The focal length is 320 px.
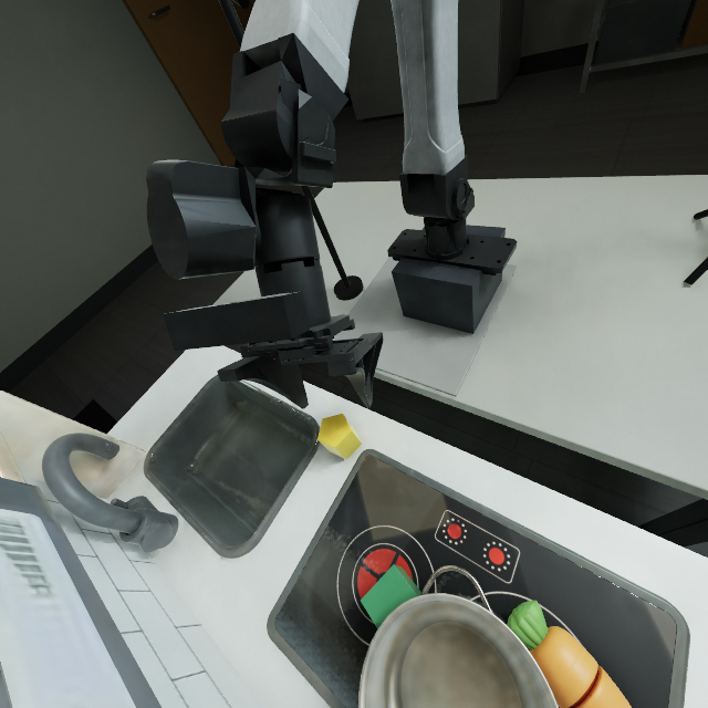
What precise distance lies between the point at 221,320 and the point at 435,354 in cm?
42.7

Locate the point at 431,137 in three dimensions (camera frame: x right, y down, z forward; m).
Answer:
(0.090, -0.250, 0.365)

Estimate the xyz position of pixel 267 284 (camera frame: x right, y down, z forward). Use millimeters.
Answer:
(-70, -56, 256)

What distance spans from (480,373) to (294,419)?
0.30 metres

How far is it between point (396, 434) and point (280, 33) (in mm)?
353

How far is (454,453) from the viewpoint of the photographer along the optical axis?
33.5 centimetres

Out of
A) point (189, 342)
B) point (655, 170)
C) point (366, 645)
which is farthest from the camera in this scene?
point (655, 170)

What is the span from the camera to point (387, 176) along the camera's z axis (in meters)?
1.93

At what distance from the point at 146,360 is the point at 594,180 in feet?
6.07

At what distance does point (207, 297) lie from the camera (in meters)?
1.76

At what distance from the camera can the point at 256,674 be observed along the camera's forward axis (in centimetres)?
27.8

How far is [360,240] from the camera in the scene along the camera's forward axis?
84.7cm

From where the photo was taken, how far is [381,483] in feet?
1.10

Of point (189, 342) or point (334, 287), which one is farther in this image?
point (334, 287)

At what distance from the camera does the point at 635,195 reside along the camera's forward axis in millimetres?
639

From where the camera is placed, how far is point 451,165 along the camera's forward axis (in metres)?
0.39

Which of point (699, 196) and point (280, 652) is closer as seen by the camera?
point (280, 652)
